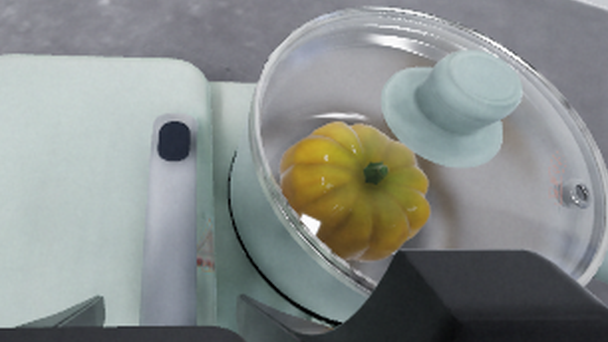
The estimated depth of the lid @ (406, 134) from the camera is 0.176 m.
In this photo, of the point at (183, 235) and the point at (52, 18), the more distant one is the point at (52, 18).
Measured from the camera, the small green pot @ (301, 259) is 0.180 m away.
The straight-line distance between the lid @ (406, 134) and the small green pot @ (301, 259) is 0.069 m.
The camera's distance to the point at (501, 136) comes out to 0.191 m.
